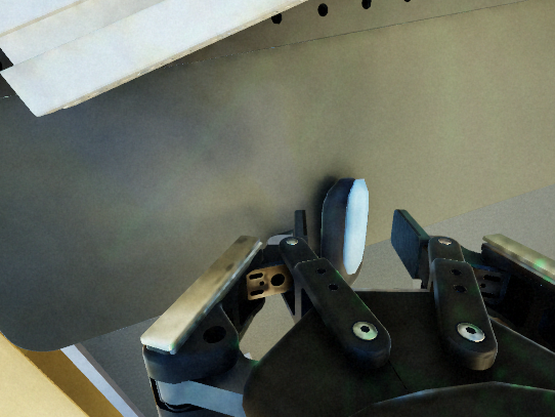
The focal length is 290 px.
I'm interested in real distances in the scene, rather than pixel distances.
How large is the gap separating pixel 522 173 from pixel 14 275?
0.39 metres

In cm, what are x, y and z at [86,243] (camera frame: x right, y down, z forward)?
(-11.6, 2.1, 18.5)

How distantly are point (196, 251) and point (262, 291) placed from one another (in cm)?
9.7

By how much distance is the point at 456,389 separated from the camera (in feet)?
0.13

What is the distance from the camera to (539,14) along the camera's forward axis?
0.19 metres

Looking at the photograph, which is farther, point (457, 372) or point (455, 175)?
point (455, 175)

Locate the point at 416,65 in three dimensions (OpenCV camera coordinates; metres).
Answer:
(0.091, -0.094, 0.186)

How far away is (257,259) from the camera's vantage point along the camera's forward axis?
11.4 cm

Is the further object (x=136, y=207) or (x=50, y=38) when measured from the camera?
(x=136, y=207)

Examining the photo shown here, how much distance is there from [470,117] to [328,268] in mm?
195

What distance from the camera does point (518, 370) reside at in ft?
0.22

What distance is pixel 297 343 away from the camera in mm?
77

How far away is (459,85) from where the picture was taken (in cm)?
19.9

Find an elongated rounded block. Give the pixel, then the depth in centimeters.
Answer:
(339, 209), 19.0 centimeters

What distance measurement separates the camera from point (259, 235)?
212mm

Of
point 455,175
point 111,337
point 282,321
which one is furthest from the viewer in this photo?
point 282,321

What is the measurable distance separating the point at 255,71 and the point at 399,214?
11.3cm

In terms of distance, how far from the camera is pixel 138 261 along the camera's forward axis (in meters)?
0.20
